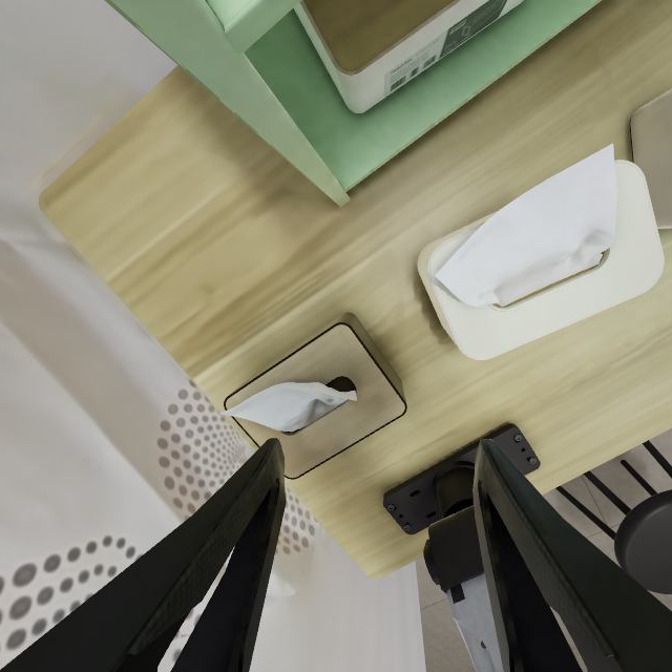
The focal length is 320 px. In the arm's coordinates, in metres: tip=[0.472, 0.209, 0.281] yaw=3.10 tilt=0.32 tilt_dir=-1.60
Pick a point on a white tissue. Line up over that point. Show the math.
White tissue: at (505, 274)
Spot straight below the gripper: (382, 309)
Gap right in the image ≈ 0.100 m
Gap up in the image ≈ 0.046 m
Image right, in the arm's axes = (cos(yaw), sin(yaw)) = (cos(3.10), sin(3.10)) = (-0.999, 0.042)
Image up, in the arm's axes = (-sin(yaw), cos(yaw)) = (-0.042, -0.999)
Move = gap right * image right + gap up * image up = 0.100 * (-0.999, 0.042) + 0.046 * (-0.042, -0.999) = (-0.102, -0.042) m
Target = tip + move = (0.472, 0.209) + (-0.102, -0.042) = (0.370, 0.167) m
Length of the move = sqrt((-0.102)^2 + (-0.042)^2) = 0.110 m
Lined up to begin with (within 0.02 m)? 0.110 >= 0.02, so no
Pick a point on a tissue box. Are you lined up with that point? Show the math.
Tissue box: at (671, 169)
Spot straight below the gripper: (382, 309)
Gap right in the image ≈ 0.257 m
Gap up in the image ≈ 0.134 m
Image right, in the arm's axes = (cos(yaw), sin(yaw)) = (cos(3.10), sin(3.10)) = (-0.999, 0.042)
Image up, in the arm's axes = (-sin(yaw), cos(yaw)) = (-0.042, -0.999)
Move = gap right * image right + gap up * image up = 0.257 * (-0.999, 0.042) + 0.134 * (-0.042, -0.999) = (-0.262, -0.123) m
Target = tip + move = (0.472, 0.209) + (-0.262, -0.123) = (0.210, 0.086) m
Length of the move = sqrt((-0.262)^2 + (-0.123)^2) = 0.289 m
Lined up (within 0.02 m)? 0.289 >= 0.02, so no
